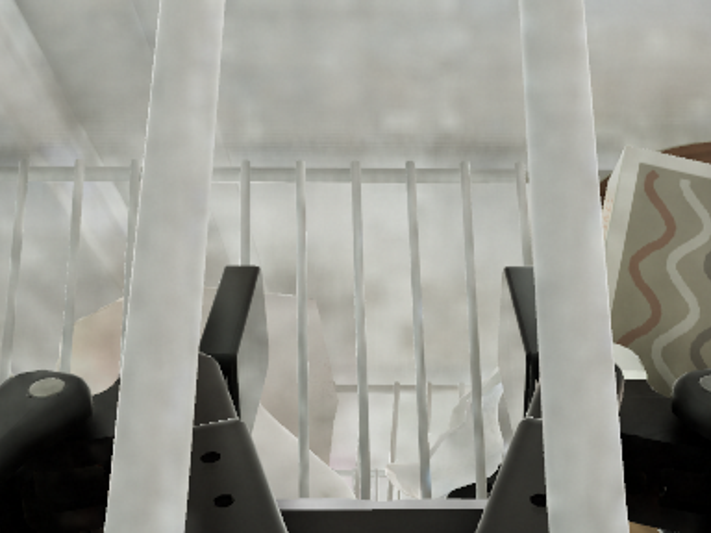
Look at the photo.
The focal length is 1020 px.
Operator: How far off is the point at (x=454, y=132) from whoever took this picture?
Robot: 9.6 in
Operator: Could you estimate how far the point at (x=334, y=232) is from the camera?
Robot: 11.8 in
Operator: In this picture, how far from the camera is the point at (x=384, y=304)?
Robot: 14.1 in
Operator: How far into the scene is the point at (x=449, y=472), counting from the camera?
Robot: 11.5 in
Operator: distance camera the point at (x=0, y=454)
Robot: 5.3 in
